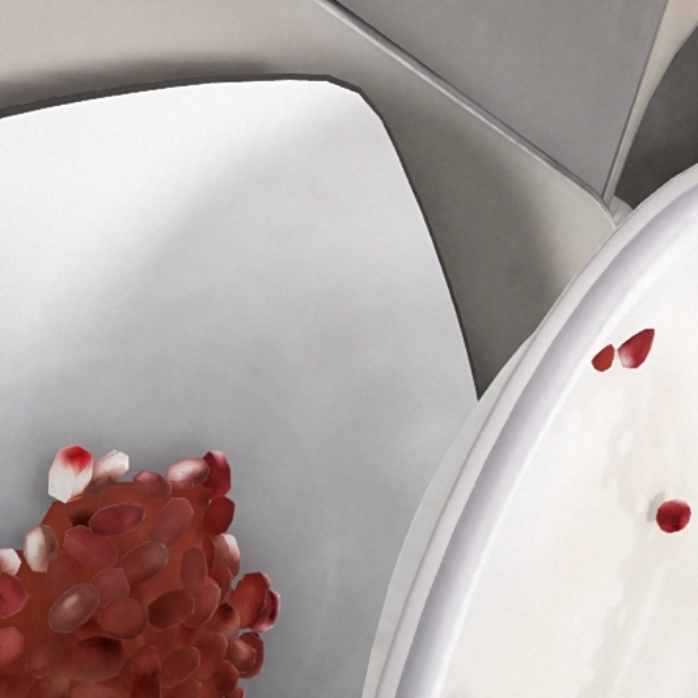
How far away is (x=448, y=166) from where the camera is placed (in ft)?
0.651

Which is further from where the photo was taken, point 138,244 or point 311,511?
point 311,511

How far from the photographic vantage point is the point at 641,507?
0.524ft

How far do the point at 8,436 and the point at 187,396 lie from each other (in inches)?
1.30

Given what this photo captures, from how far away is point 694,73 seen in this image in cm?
43.1

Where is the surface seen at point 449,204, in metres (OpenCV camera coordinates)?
(0.024, -0.034, 0.202)

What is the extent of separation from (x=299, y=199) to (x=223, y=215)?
1.5 centimetres

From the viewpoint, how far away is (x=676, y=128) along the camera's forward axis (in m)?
0.513

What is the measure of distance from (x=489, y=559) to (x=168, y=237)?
7.4 cm

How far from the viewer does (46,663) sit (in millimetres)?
130

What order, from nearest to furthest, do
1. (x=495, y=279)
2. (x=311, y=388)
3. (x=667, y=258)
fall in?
1. (x=667, y=258)
2. (x=311, y=388)
3. (x=495, y=279)

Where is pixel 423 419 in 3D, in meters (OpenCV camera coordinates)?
(0.017, 0.016, 0.191)

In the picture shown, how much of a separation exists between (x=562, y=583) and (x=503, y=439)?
2.84 inches

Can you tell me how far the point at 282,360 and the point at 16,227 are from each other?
0.197 ft

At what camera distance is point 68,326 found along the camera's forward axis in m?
0.137

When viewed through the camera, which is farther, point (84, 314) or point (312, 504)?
point (312, 504)

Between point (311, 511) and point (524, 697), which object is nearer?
point (524, 697)

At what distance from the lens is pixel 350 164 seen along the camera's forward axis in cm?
15.6

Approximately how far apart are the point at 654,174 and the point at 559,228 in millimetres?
409

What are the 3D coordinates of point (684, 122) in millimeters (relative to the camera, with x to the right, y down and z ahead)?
(195, -132, 497)

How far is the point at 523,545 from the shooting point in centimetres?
13.1

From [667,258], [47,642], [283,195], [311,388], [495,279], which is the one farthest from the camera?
[495,279]

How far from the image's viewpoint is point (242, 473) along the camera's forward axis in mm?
170
